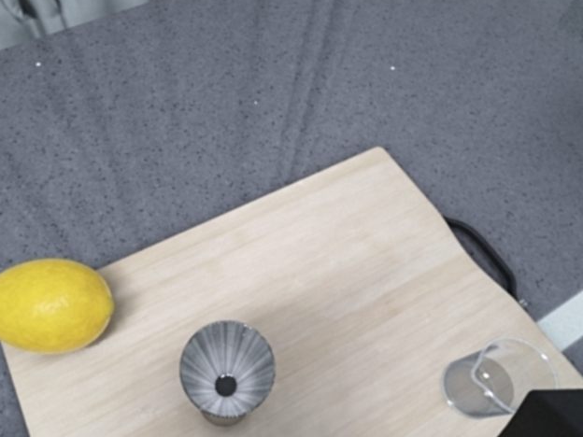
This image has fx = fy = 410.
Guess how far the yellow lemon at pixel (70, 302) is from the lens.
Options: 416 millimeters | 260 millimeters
260 millimeters
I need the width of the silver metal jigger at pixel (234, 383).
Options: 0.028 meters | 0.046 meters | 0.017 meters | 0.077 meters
0.046 meters
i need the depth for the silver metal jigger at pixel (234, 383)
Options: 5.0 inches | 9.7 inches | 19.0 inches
9.7 inches
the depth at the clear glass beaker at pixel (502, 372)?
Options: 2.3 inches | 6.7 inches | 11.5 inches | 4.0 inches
11.5 inches
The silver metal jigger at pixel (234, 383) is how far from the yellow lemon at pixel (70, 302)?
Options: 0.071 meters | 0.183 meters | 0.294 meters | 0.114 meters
0.114 meters
